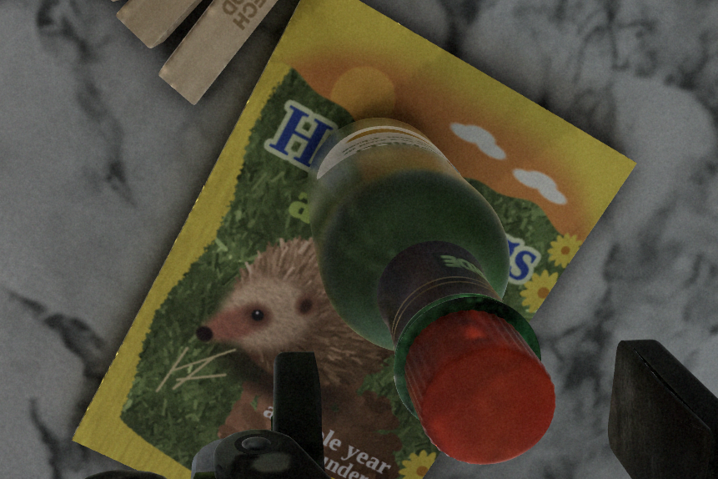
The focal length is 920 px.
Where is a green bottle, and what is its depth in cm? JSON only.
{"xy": [377, 196], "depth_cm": 22.0}
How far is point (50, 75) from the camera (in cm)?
31.4
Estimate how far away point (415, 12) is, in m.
0.31
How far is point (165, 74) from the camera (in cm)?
29.0
